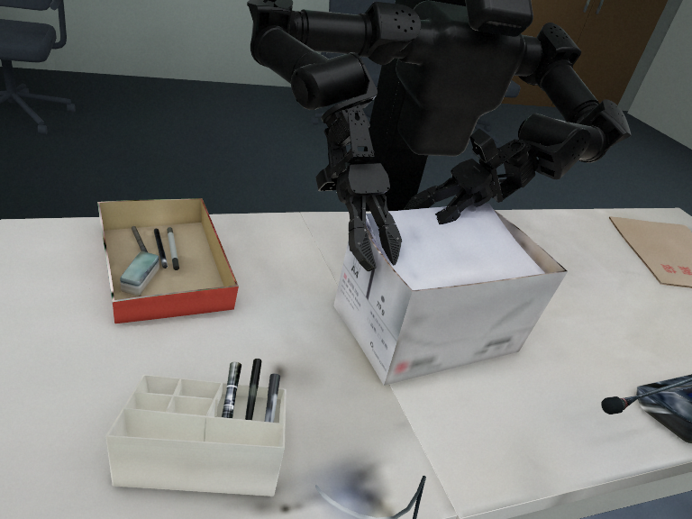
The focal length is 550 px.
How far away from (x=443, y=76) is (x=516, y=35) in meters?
0.19

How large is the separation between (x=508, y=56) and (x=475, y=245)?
1.951 feet

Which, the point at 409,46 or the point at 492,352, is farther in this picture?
the point at 409,46

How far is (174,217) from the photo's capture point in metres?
1.28

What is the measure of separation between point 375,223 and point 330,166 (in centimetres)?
13.5

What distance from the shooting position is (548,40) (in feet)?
4.60

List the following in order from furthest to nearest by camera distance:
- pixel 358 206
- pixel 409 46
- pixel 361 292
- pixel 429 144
pixel 429 144, pixel 409 46, pixel 361 292, pixel 358 206

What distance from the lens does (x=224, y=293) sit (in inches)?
41.17

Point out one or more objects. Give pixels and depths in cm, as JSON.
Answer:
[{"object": "shallow open cardboard box", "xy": [195, 237], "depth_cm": 126.1}, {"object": "white cardboard box", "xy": [451, 324], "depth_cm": 97.1}, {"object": "thick black marker", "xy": [231, 402], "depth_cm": 83.2}, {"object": "short grey marker", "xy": [275, 377], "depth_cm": 86.3}, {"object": "teal-topped rectangular block", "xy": [135, 285], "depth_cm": 105.4}, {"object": "brown file envelope", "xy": [670, 250], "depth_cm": 162.1}]

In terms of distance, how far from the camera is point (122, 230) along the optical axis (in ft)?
4.05

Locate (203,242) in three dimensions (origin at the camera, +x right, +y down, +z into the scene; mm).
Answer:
(-325, -38, 1249)

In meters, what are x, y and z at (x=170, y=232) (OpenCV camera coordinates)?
(-0.396, -0.060, 1.237)

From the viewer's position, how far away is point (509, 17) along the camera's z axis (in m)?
1.23

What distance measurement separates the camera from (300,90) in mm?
971

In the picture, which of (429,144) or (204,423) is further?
(429,144)

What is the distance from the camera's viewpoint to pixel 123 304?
974 millimetres

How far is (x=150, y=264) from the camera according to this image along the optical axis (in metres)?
1.10

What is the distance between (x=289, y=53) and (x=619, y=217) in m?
1.25
